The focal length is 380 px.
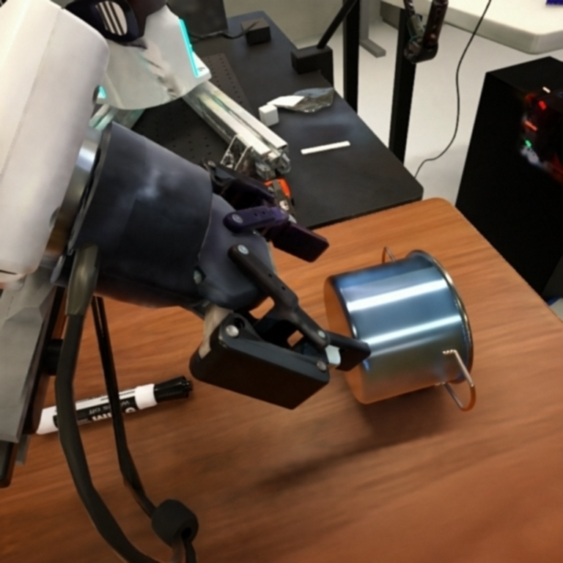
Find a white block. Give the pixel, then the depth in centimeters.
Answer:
(271,117), 62.8 centimeters

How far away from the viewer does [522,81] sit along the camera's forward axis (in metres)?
1.084

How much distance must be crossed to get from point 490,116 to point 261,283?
4.253 feet

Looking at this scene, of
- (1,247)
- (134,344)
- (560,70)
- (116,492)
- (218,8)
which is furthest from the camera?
(560,70)

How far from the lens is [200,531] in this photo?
24.4cm

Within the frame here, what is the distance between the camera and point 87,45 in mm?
92

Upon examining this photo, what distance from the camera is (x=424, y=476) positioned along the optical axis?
248 mm

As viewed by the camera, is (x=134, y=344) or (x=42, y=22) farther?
(x=134, y=344)

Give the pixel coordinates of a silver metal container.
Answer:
(366,304)

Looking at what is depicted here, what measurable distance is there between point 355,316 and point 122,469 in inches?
6.45

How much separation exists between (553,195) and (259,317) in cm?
105.7

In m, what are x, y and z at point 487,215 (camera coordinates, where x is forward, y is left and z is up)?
(1.331, -0.711, 0.229)

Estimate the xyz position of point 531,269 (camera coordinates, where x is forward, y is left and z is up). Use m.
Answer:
(1.197, -0.779, 0.038)

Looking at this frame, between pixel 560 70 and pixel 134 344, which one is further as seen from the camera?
pixel 560 70

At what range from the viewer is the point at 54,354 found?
0.619ft

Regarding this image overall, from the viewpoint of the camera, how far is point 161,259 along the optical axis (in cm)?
15.6

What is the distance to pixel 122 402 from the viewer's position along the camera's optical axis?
0.293 metres

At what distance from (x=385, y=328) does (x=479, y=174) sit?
1306 mm

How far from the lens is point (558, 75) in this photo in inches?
42.58

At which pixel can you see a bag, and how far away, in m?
[308, 105], 0.647 m
